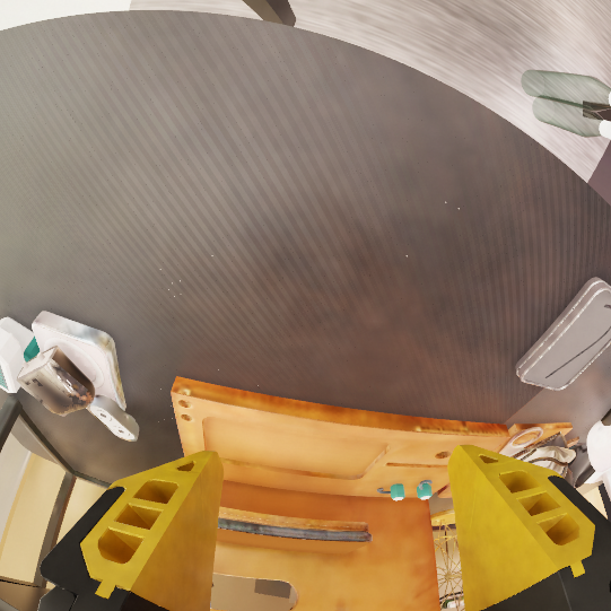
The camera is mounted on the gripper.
1. How far is pixel (272, 438) from the grey rectangular case located at (587, 315) (cm)?
approx. 24 centimeters
2. Tell me the distance from the camera to the grey rectangular case located at (587, 315). (Unit: cm)
approx. 15 centimeters
3. How much is the distance from pixel (182, 396) to pixel (252, 403) (cm)?
approx. 5 centimeters
4. Is it the case that pixel (453, 465) is closer to the camera than pixel (412, 463)?
yes
5. What's the range from the camera to pixel (182, 396) (cm)?
approx. 20 centimeters
